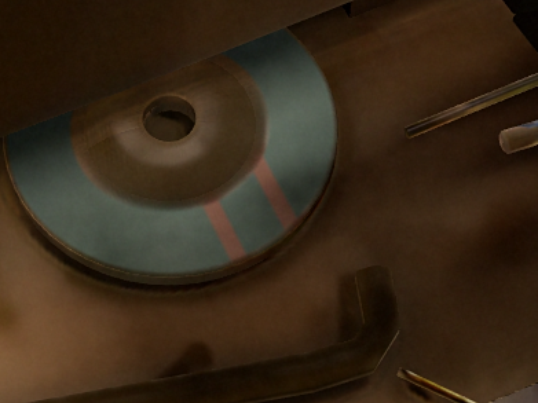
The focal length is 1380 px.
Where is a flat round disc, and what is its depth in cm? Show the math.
Pixel: (244, 118)
Edges: (42, 234), (338, 119)
Size in the image = √((338 - 42)² + (234 - 119)²) = 318 px
True size ≈ 9.4 cm
Distance from the camera = focal length × true size / size in the image = 1380 × 9.4 / 318 = 40.8 cm
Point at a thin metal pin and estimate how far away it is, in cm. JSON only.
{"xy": [442, 391], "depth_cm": 36.9}
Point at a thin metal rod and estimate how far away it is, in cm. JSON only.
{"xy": [524, 138], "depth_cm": 40.2}
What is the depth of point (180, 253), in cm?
38.9
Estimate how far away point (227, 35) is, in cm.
40.9
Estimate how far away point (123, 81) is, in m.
0.406
